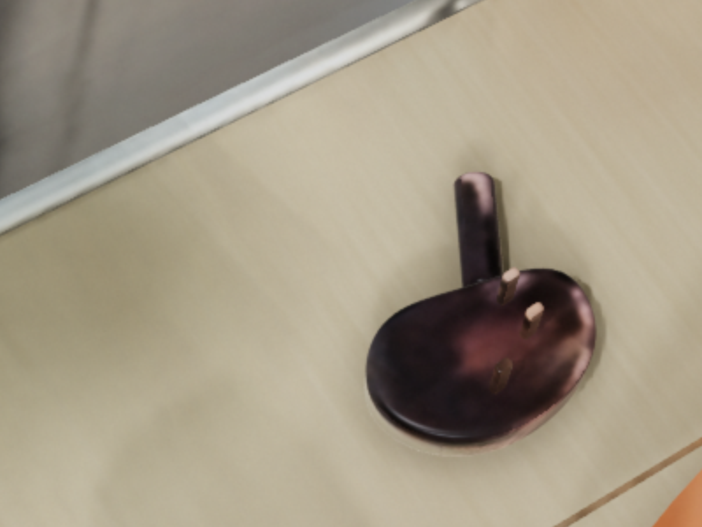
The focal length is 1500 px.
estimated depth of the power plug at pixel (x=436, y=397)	422 mm.
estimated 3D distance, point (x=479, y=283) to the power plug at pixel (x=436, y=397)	38 mm.
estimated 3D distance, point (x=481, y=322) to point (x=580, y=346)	29 mm.
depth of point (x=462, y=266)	448 mm.
